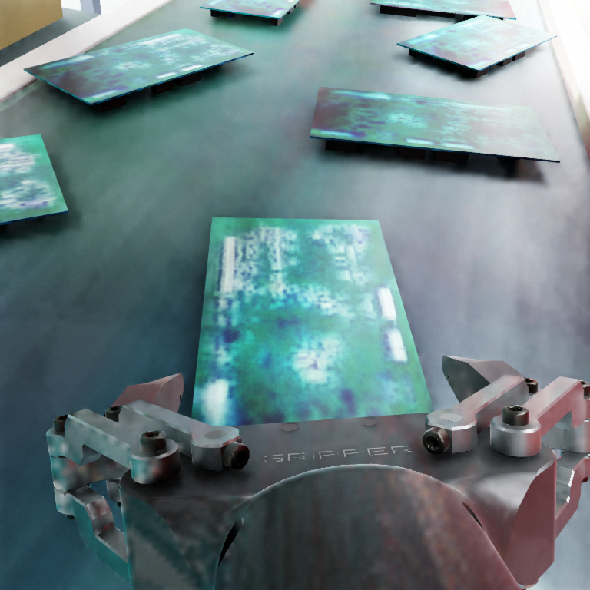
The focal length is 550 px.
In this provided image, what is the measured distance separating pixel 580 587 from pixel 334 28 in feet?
2.065

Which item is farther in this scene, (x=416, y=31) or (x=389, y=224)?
(x=416, y=31)

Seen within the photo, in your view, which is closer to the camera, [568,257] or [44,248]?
[44,248]

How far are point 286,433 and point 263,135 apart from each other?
342 millimetres

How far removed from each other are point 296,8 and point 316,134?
0.391 metres

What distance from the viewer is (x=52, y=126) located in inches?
16.82

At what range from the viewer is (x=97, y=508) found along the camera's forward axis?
14.1 centimetres

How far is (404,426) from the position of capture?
0.440ft

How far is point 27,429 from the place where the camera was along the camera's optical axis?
0.225 meters

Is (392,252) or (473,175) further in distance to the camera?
(473,175)

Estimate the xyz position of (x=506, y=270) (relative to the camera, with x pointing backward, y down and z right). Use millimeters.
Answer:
(-323, -15, 124)

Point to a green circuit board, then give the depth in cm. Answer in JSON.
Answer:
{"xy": [122, 71], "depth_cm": 48.4}

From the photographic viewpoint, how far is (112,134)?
42.3 cm

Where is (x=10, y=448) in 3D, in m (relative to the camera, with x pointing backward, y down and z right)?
(-0.218, 0.061, -0.113)

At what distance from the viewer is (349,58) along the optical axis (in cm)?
58.3

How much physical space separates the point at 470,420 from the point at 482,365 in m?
0.069

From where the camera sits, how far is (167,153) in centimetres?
40.6

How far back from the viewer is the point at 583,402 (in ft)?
0.473
